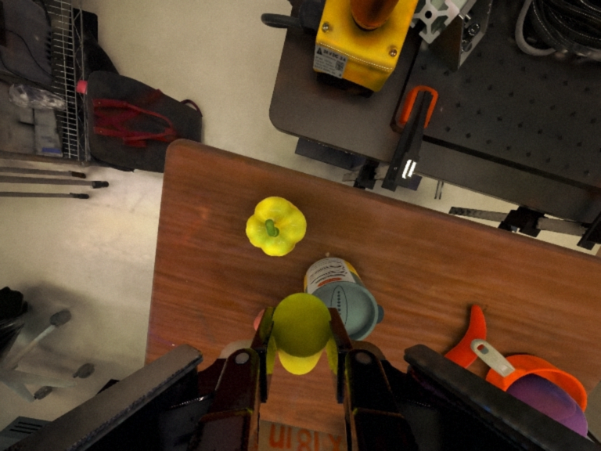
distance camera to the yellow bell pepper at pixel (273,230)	131 mm
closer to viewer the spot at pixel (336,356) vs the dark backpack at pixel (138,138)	the spot at pixel (336,356)
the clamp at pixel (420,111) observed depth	190 mm
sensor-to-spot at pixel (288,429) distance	289 mm
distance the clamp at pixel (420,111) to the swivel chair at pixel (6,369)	2100 mm
